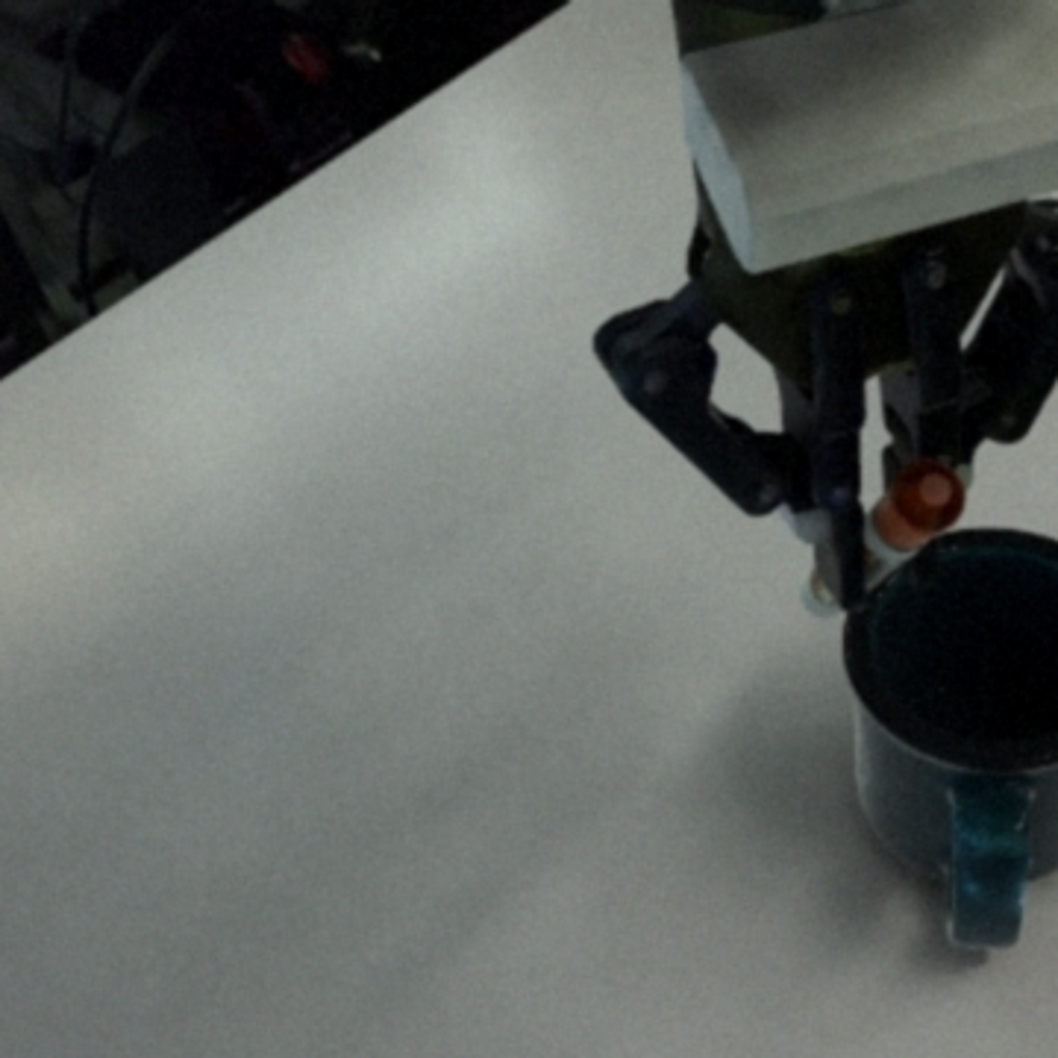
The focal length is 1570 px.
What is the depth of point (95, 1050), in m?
0.562
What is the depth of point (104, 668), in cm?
67.7
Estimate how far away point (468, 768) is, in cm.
63.0
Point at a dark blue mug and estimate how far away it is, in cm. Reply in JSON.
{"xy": [1009, 794], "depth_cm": 50.9}
